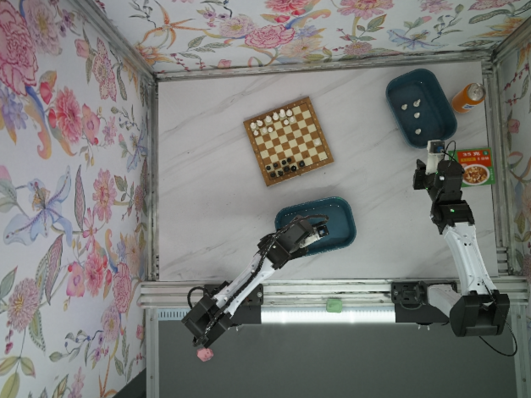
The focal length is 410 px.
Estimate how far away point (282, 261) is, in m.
1.03
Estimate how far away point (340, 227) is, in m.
1.35
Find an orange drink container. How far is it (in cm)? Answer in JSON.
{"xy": [475, 93], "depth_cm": 122.7}
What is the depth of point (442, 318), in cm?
128.7
